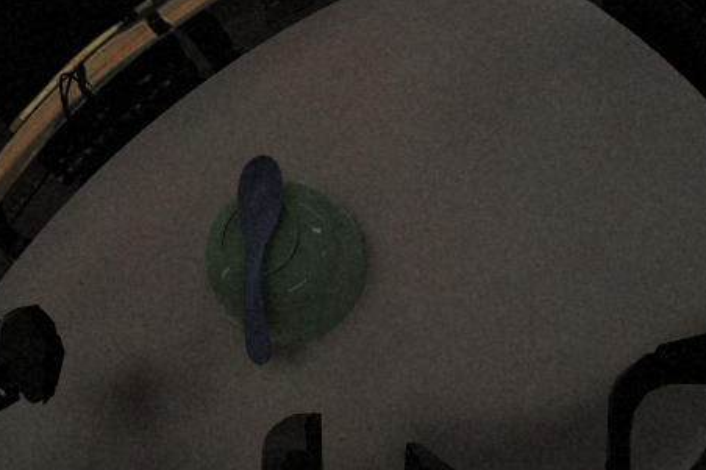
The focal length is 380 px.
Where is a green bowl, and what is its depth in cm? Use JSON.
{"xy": [303, 259], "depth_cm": 27.6}
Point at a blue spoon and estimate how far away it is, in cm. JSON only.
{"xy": [264, 214], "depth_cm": 28.1}
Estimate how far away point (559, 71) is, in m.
0.372
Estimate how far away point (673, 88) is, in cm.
34.7
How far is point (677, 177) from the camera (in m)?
0.318
